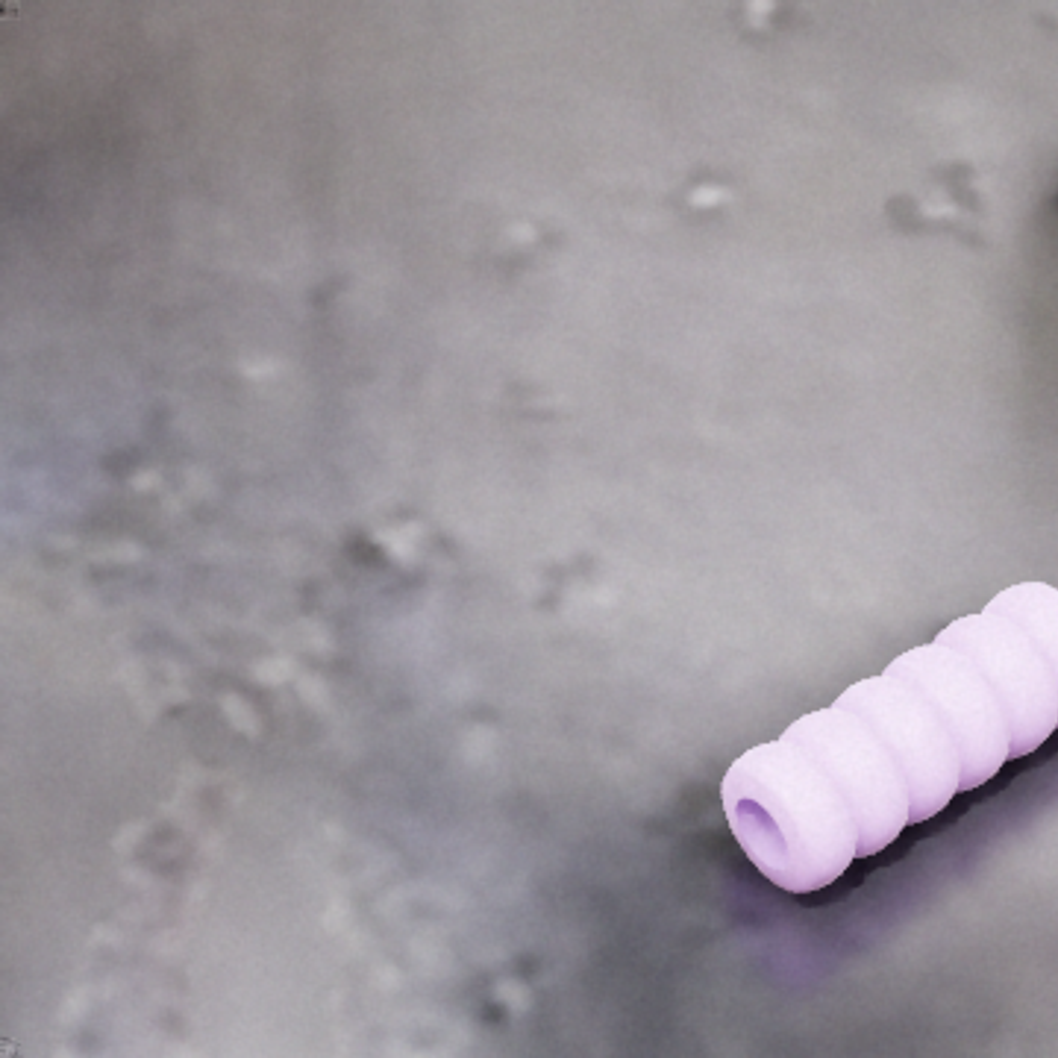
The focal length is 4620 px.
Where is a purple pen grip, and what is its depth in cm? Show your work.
Location: (871, 777)
Edge pixels: (878, 676), (952, 793)
Span in the image = sqrt((952 - 878)^2 + (793 - 676)^2) = 138 px
Actual span ≈ 1.3 cm
Depth = focal length * actual span / span in the image = 4620 * 1.3 / 138 = 43.5 cm
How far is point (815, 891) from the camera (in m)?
0.427
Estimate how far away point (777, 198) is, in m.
0.484
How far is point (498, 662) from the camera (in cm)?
44.2
